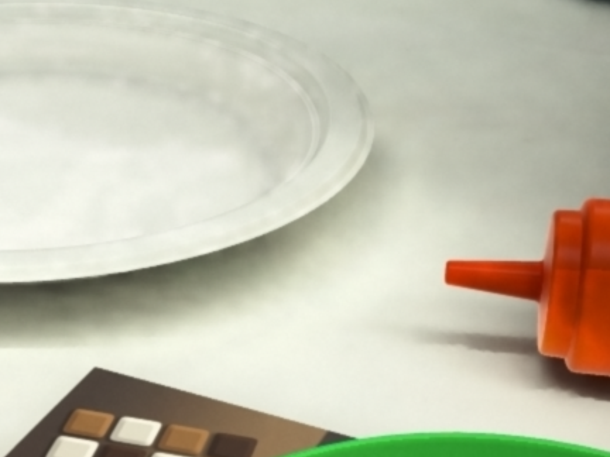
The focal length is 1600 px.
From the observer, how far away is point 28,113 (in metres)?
0.441

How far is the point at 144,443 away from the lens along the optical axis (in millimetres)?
271

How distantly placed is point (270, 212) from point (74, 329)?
50 millimetres

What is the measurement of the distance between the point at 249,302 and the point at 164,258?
0.029 m

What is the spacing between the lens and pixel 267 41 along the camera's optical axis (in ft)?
1.470

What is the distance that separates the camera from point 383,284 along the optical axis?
1.205 ft

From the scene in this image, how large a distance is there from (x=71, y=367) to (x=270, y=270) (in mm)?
61

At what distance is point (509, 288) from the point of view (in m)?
0.331

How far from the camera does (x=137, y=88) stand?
18.12 inches

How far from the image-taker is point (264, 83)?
0.440 m

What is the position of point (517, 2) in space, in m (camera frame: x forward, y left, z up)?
(0.540, -0.069, 0.074)

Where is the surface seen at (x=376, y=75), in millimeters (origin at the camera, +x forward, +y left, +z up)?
(479, -21, 45)

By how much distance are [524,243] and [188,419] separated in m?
0.135

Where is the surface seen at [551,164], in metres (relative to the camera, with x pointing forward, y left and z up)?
(0.428, -0.064, 0.016)

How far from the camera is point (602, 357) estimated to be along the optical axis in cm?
32.1

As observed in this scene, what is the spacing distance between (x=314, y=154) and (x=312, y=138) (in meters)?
0.010

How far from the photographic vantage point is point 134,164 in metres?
0.414
